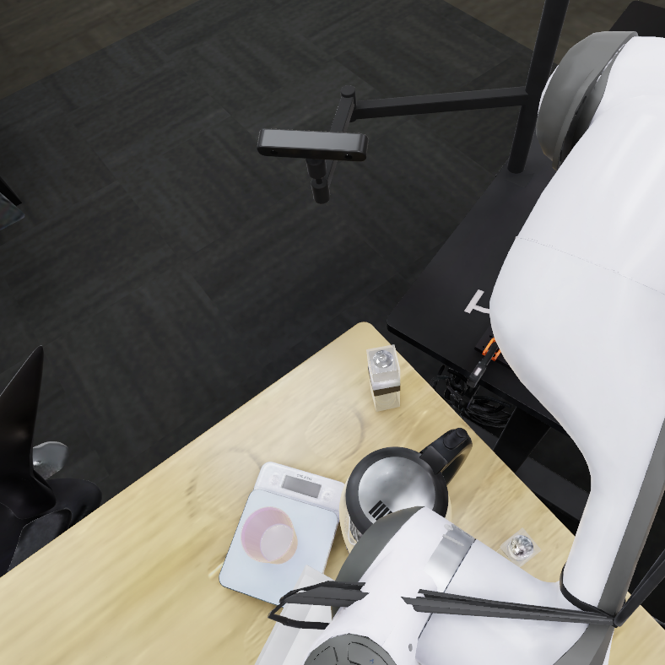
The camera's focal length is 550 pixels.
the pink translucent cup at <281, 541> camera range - 32.9 in
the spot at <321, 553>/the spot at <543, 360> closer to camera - the spot at <543, 360>
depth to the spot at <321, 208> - 88.9 in
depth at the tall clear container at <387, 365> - 32.5 in
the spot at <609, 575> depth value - 13.1 in
